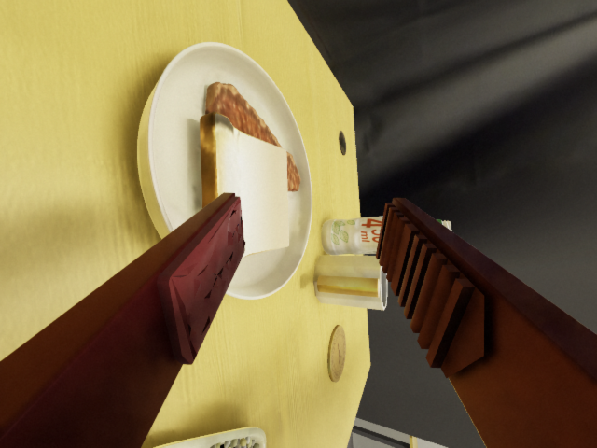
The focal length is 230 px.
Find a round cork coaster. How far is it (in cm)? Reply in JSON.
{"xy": [338, 363], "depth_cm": 43.9}
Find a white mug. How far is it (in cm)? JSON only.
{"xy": [368, 284], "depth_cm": 29.1}
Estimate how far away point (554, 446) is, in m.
0.026
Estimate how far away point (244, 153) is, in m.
0.192
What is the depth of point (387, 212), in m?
0.072
